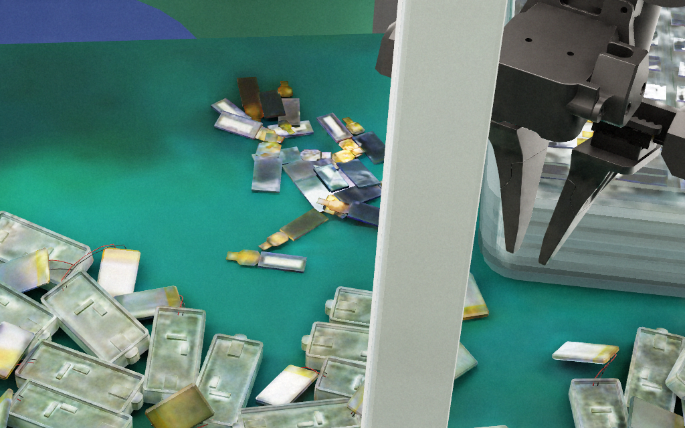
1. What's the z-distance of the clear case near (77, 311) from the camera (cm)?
84.1
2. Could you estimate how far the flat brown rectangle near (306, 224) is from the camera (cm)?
91.8
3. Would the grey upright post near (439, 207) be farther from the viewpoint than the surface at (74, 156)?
no
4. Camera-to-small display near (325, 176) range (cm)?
94.7
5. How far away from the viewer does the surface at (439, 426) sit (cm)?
73.3
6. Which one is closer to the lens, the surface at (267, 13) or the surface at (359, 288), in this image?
surface at (359, 288)
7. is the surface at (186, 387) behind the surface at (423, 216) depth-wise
yes
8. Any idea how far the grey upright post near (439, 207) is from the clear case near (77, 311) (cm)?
26.8
